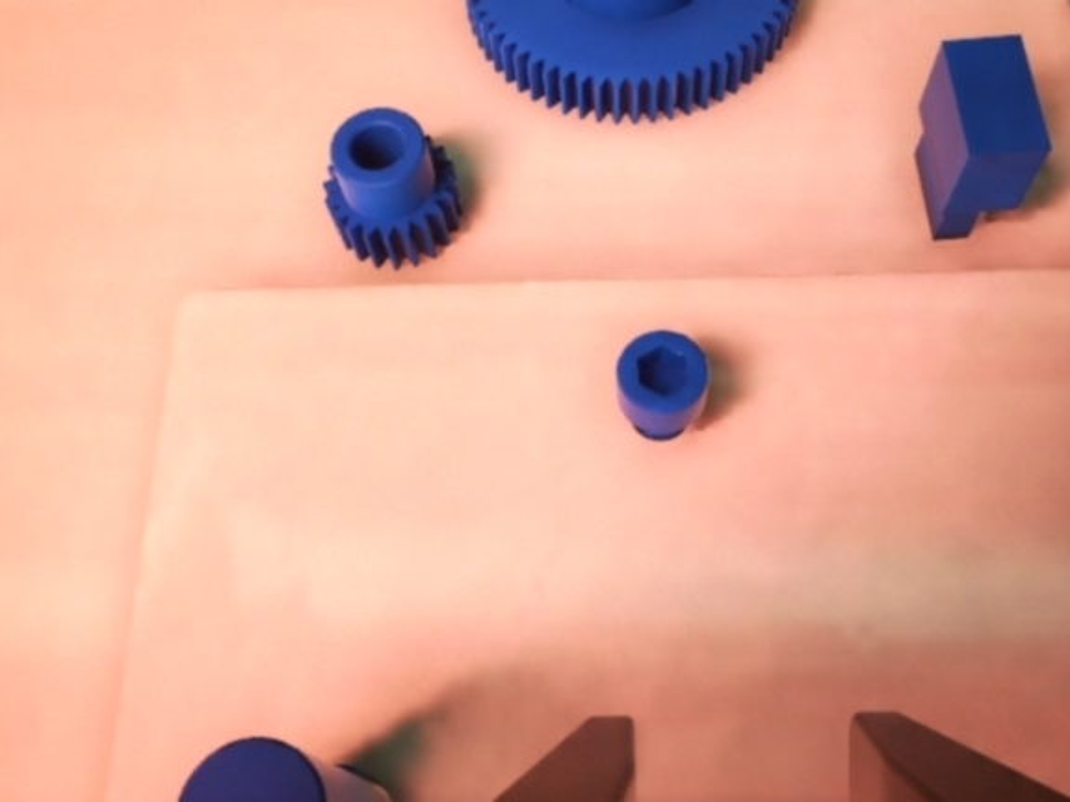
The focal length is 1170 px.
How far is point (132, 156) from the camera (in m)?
0.212
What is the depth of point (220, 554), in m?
0.167
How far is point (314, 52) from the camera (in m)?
0.219
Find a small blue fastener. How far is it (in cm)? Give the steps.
Location: (660, 409)
Edges: (616, 386), (707, 386)
Span in the image = 707 - 616 = 91 px
Actual span ≈ 1.2 cm
Depth = focal length × actual span / span in the image = 1170 × 1.2 / 91 = 15.4 cm
